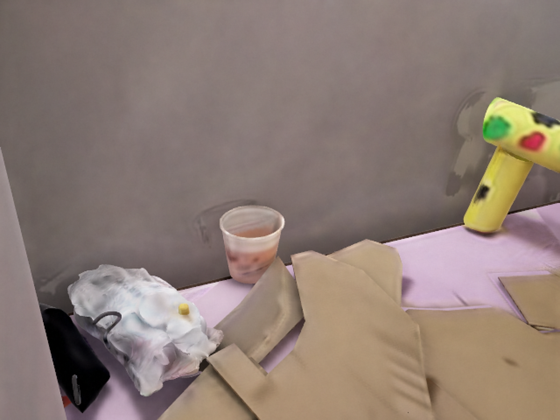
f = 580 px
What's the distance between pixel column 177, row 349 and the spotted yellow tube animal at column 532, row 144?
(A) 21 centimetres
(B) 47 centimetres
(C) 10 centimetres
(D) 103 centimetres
B
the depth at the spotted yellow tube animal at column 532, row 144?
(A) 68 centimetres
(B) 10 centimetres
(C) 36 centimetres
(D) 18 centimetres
A
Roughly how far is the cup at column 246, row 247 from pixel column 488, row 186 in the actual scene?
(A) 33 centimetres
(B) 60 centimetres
A
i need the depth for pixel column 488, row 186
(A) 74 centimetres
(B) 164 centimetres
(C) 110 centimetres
A
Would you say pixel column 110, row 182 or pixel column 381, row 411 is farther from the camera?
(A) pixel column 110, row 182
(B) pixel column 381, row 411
A
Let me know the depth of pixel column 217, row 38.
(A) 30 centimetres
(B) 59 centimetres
B
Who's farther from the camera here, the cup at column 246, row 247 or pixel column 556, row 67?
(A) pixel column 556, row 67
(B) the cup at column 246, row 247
A
